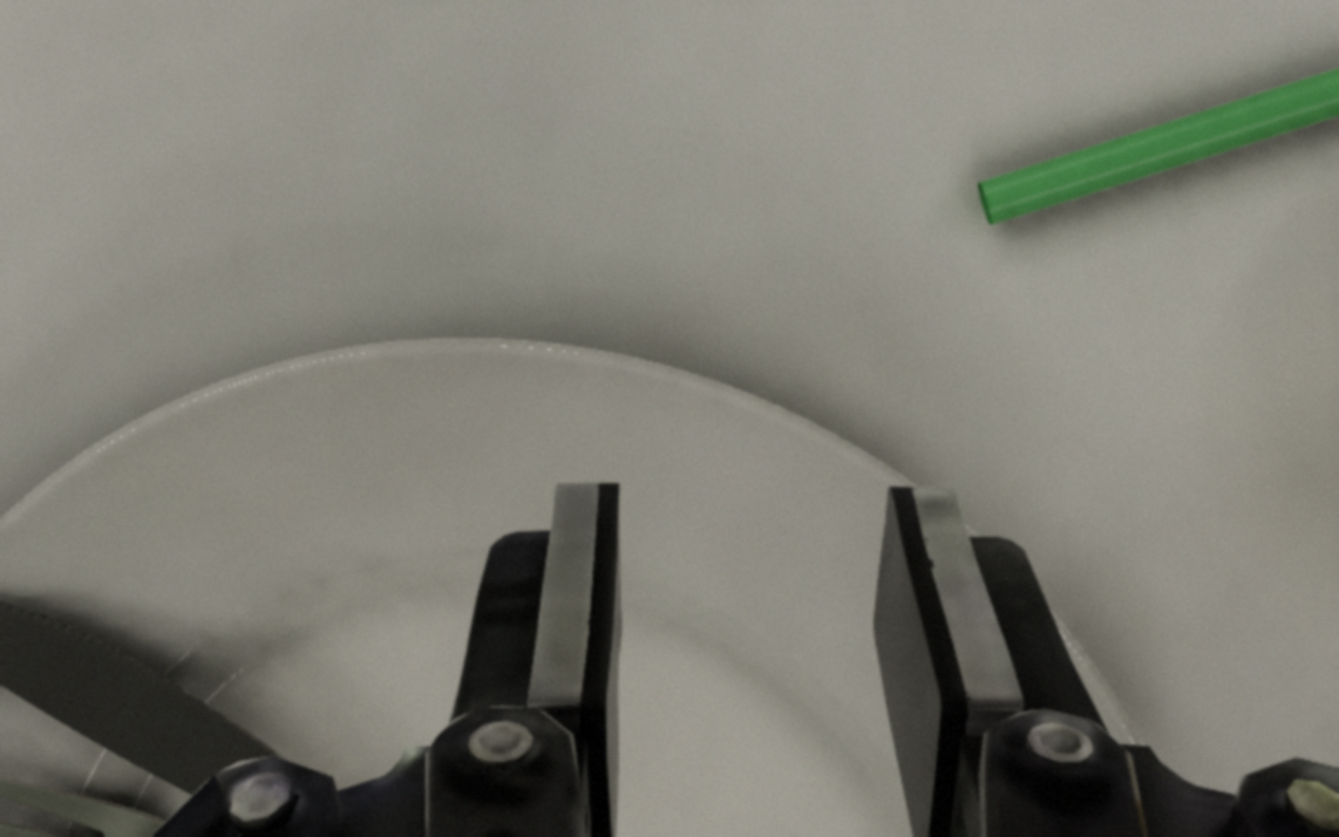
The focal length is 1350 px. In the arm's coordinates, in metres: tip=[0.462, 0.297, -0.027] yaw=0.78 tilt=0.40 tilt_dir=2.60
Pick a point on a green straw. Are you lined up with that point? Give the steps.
Green straw: pixel (1039, 189)
Spot straight below the gripper: (769, 457)
Offset right in the picture ~ 0.046 m
Offset up in the picture ~ 0.045 m
Picture right, in the arm's axes = (cos(yaw), sin(yaw)) = (cos(0.78), sin(0.78)) = (0.711, 0.703)
Picture up, in the arm's axes = (-sin(yaw), cos(yaw)) = (-0.703, 0.711)
Move = offset right * picture right + offset up * picture up = 0.046 * (0.711, 0.703) + 0.045 * (-0.703, 0.711) = (0.001, 0.064) m
Goal = tip + move = (0.462, 0.297) + (0.001, 0.064) = (0.463, 0.361) m
Length of the move = sqrt(0.001**2 + 0.064**2) = 0.064 m
Lined up (within 0.02 m)? 0.064 >= 0.02, so no
